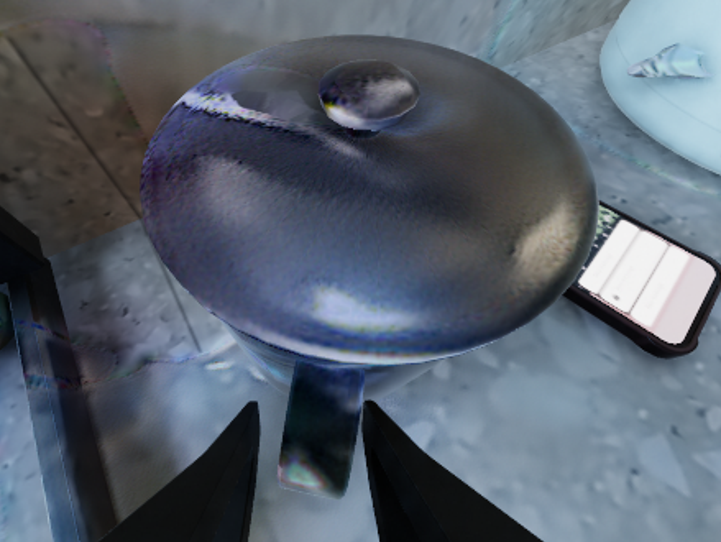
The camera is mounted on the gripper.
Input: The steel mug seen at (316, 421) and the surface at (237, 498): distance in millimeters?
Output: Roughly 38 mm.
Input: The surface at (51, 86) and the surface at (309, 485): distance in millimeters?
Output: Roughly 205 mm.
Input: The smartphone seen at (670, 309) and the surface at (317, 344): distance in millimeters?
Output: Roughly 248 mm.
